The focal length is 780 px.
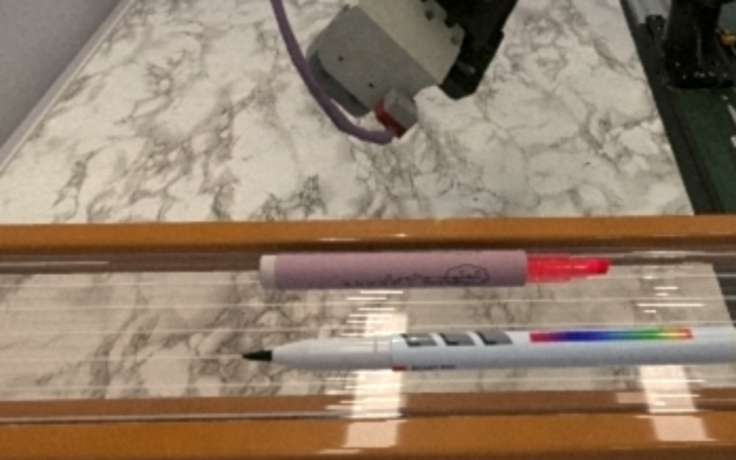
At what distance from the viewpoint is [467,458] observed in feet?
0.605

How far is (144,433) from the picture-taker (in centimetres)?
19.2

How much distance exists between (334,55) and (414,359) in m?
0.232

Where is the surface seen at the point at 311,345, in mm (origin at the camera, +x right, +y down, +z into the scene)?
(-15, 31, 206)

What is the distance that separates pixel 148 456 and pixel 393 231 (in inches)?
4.14

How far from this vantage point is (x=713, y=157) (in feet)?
2.707

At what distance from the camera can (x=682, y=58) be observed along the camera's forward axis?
3.203 feet

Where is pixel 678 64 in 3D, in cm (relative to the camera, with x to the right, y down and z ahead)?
(38.1, -20.1, 96.1)

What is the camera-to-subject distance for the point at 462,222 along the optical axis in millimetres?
256

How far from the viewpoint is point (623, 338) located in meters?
0.201

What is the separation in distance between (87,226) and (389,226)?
0.320 feet

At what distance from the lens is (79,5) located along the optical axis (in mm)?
1080

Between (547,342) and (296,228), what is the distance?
0.307 ft

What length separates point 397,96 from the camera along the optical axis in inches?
15.80
